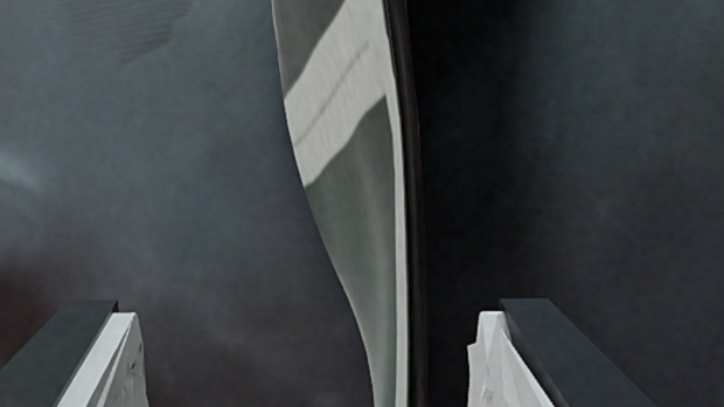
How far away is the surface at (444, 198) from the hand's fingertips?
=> around 3.1 in
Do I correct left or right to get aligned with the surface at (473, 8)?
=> right
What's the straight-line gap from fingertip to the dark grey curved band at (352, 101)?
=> around 2.2 in
